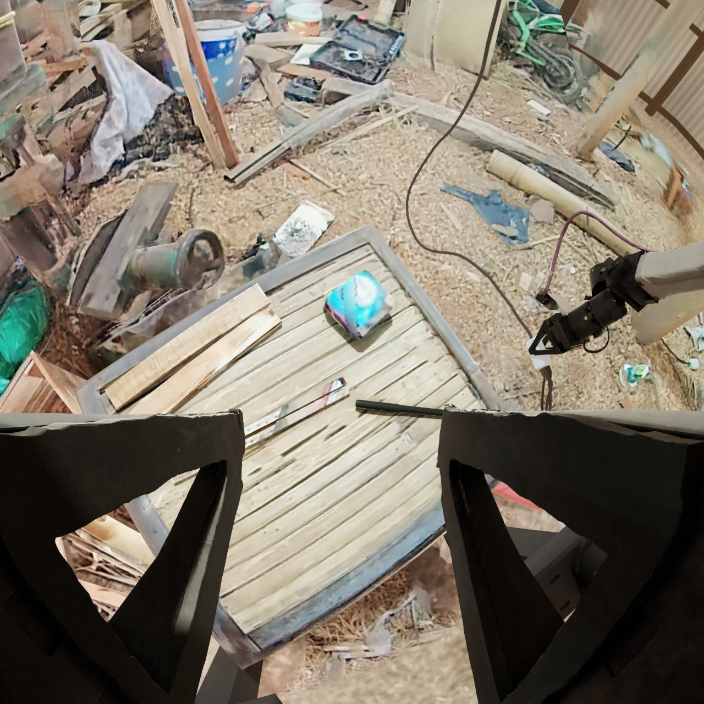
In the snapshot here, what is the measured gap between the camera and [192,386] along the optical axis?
334 millimetres

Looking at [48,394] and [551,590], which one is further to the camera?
[48,394]

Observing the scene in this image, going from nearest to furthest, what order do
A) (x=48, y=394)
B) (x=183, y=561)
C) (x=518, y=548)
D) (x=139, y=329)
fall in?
(x=183, y=561), (x=518, y=548), (x=48, y=394), (x=139, y=329)

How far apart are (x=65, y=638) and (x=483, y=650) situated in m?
0.058

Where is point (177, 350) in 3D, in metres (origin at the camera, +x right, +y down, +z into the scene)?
(-0.178, -0.002, 0.339)

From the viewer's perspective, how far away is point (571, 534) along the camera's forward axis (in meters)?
0.325

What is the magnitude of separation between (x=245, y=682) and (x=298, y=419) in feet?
1.309

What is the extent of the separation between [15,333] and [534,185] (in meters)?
1.457

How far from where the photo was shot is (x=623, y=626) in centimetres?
1.9

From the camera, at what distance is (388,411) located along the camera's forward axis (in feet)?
1.194

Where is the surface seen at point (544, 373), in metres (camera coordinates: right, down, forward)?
(0.369, 0.041, 0.624)

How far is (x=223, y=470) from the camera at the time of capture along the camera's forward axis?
68mm

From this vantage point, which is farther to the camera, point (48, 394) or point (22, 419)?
point (48, 394)

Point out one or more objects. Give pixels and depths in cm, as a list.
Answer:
- thin flat strip [273,429]: 33.8 cm
- wooden strip [137,375]: 32.2 cm
- blue scrap [498,219]: 95.3 cm
- bright blue block [355,296]: 37.4 cm

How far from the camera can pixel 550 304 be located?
0.597 m

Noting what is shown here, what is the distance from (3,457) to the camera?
0.018 m

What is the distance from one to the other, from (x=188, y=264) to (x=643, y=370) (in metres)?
1.076

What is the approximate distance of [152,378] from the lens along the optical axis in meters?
0.327
